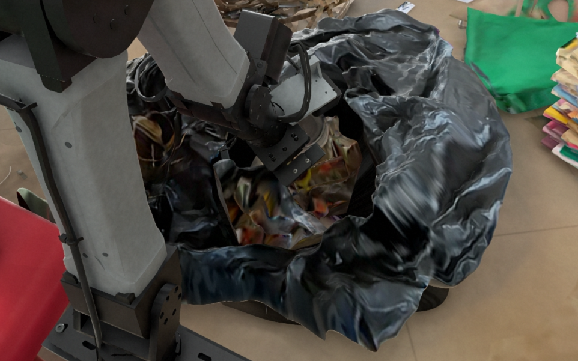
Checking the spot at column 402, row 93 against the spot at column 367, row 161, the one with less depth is the spot at column 402, row 93.
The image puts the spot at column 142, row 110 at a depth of 82.0 centimeters.
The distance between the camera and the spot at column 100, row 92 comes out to 26.5 centimeters.
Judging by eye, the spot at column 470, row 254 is 68.7 centimeters from the camera.
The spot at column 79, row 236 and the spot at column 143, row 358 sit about 14.4 centimeters from each other.
